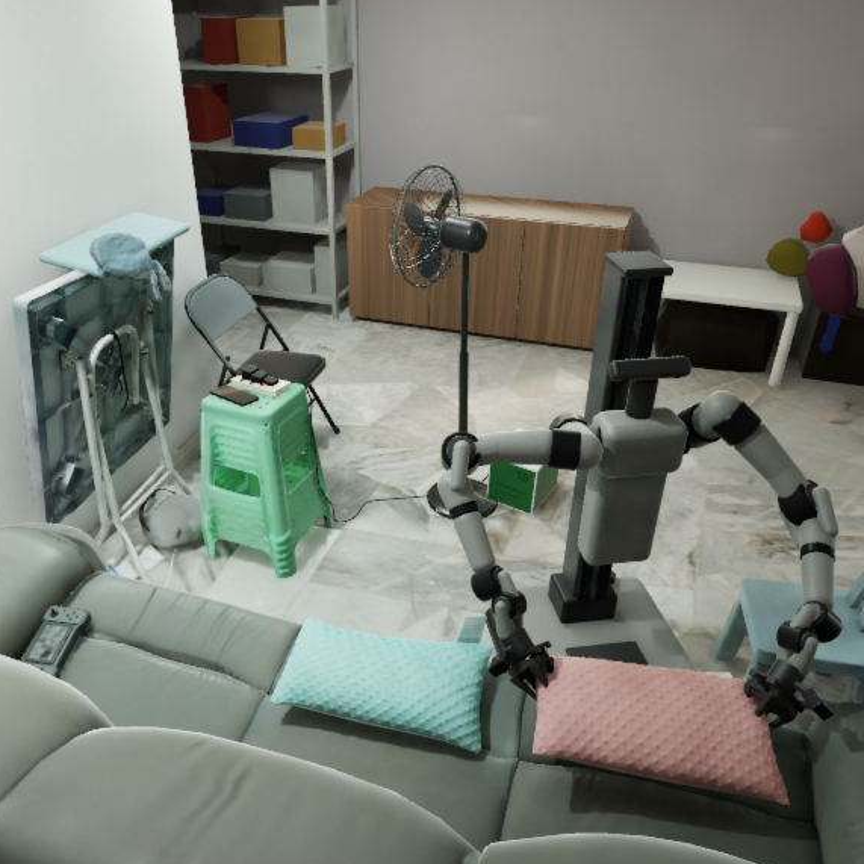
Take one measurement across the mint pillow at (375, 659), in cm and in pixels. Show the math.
Real span ≈ 41.3 cm
Endpoints: (296, 640), (482, 685)
Apparent span = √((482 - 296)² + (685 - 640)²) = 191 px
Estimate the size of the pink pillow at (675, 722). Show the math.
Real span ≈ 42.5 cm
Endpoints: (537, 694), (771, 742)
Apparent span = √((771 - 537)² + (742 - 694)²) = 239 px
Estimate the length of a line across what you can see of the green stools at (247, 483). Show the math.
Real span ≈ 43.0 cm
Endpoints: (201, 487), (323, 477)
Apparent span = √((323 - 201)² + (487 - 477)²) = 122 px
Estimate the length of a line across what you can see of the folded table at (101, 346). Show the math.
Real span ≈ 100.6 cm
Endpoints: (100, 227), (105, 536)
Apparent span = √((105 - 100)² + (536 - 227)²) = 309 px
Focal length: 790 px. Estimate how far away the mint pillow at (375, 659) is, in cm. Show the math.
Depth = focal length · real span / apparent span = 790 · 41.3 / 191 = 170.8 cm
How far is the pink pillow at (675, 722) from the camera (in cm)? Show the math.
Depth = focal length · real span / apparent span = 790 · 42.5 / 239 = 140.5 cm
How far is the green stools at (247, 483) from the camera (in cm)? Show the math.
Depth = focal length · real span / apparent span = 790 · 43.0 / 122 = 278.4 cm
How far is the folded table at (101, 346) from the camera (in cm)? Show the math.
Depth = focal length · real span / apparent span = 790 · 100.6 / 309 = 257.2 cm
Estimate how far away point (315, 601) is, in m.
2.62
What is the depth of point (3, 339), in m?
2.30
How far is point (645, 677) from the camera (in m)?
1.53
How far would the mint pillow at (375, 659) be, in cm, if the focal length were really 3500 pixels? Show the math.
Depth = focal length · real span / apparent span = 3500 · 41.3 / 191 = 756.8 cm
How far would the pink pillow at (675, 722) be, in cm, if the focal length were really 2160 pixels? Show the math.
Depth = focal length · real span / apparent span = 2160 · 42.5 / 239 = 384.1 cm
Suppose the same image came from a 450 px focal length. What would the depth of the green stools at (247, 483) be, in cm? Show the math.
Depth = focal length · real span / apparent span = 450 · 43.0 / 122 = 158.6 cm
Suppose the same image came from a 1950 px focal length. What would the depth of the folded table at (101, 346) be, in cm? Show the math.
Depth = focal length · real span / apparent span = 1950 · 100.6 / 309 = 634.9 cm
